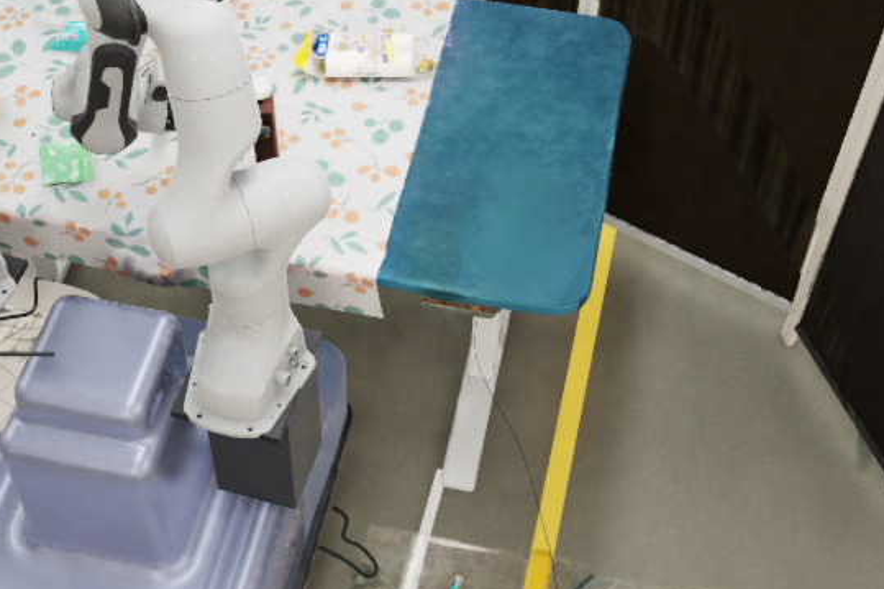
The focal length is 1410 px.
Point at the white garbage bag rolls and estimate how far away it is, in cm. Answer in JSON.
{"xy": [386, 61], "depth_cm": 254.3}
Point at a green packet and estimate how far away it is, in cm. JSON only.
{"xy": [74, 163], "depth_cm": 241.3}
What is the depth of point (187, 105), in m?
1.78
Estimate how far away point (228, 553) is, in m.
2.34
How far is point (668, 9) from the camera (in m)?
2.71
